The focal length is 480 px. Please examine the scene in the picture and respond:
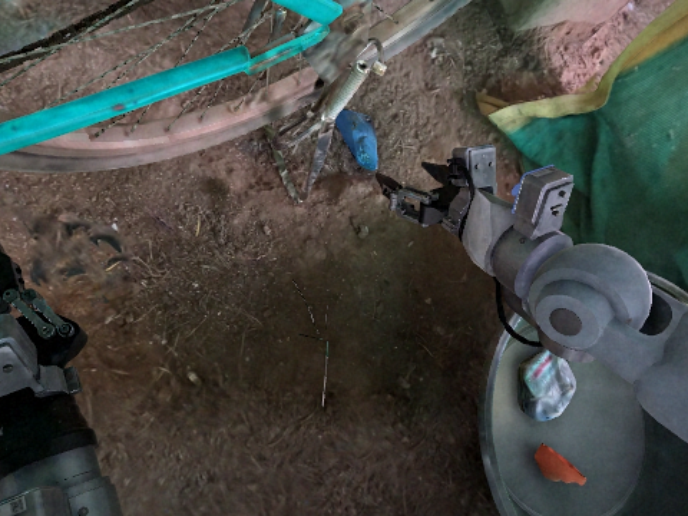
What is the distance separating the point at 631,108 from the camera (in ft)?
2.695

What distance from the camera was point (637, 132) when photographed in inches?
32.40

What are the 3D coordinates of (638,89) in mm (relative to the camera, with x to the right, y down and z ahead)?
(479, -275, 809)

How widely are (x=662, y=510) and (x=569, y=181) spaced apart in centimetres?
54.6

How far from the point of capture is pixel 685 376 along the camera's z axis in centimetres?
37.0

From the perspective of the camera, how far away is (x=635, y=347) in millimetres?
391

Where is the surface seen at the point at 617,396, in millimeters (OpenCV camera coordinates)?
(420, 213, 763)

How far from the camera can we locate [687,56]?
744 mm

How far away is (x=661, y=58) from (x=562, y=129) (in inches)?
6.57

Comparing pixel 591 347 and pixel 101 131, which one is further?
pixel 101 131

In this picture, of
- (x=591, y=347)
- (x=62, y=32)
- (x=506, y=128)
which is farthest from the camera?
(x=506, y=128)

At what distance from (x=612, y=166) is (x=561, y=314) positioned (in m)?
0.523

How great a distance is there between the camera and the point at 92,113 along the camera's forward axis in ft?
0.985

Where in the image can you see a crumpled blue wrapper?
(363, 132)

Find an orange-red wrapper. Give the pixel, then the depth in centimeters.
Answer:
(552, 469), 66.9 centimeters

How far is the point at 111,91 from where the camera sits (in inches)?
11.90

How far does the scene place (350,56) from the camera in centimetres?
38.1

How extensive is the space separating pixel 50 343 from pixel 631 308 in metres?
0.456

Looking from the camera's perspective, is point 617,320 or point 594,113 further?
point 594,113
